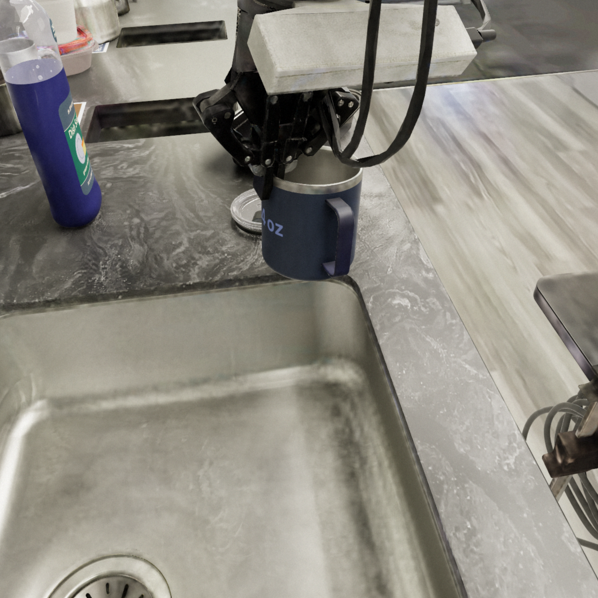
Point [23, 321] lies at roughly 61 cm from the camera.
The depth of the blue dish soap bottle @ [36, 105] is 59 cm.
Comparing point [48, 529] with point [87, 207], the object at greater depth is point [87, 207].
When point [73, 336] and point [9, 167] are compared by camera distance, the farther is point [9, 167].
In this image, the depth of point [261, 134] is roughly 44 cm.
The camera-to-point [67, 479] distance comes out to 60 cm.
